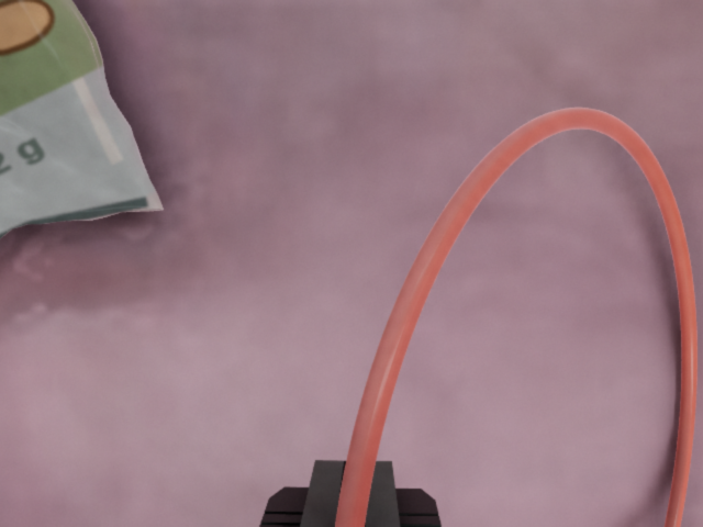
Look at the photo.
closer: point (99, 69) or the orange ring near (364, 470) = orange ring near (364, 470)
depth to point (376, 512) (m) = 0.125
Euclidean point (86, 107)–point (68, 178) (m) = 0.017
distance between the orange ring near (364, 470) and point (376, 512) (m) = 0.018
